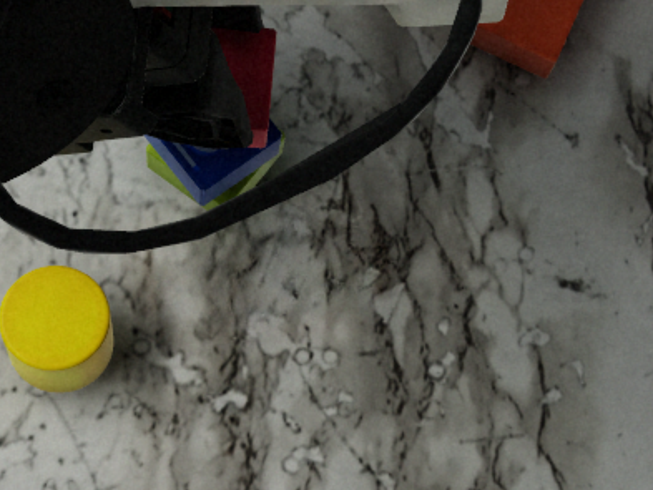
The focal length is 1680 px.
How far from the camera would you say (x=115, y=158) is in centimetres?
51.7

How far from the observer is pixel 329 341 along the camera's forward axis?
0.506m

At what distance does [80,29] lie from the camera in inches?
10.65

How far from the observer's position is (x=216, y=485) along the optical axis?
490mm

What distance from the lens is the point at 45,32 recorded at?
26.7cm

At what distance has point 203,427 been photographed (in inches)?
19.49

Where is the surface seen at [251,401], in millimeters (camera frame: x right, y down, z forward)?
(-22, 46, 498)

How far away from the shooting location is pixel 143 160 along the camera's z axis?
51.7 cm

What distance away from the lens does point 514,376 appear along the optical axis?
19.99 inches

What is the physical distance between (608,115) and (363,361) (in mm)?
115

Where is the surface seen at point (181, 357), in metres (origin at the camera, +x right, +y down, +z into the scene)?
(-0.042, 0.033, 0.500)
